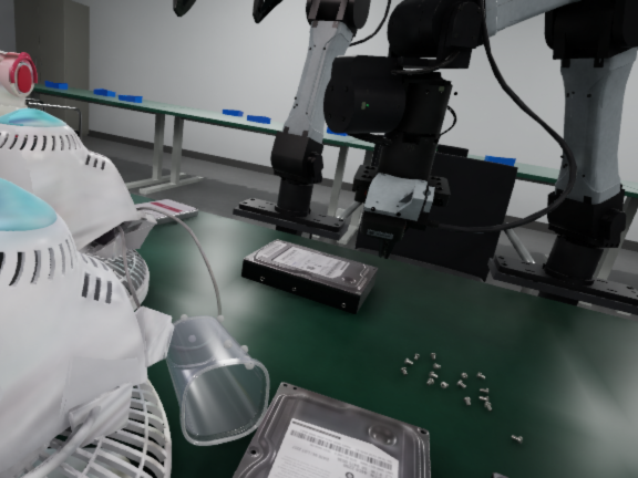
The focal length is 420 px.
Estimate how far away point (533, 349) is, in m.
0.45
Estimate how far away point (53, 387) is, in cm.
18.1
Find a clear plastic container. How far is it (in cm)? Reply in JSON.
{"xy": [215, 382], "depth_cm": 31.6}
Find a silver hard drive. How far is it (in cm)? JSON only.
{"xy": [285, 262], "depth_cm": 50.7}
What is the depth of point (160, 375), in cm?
32.0
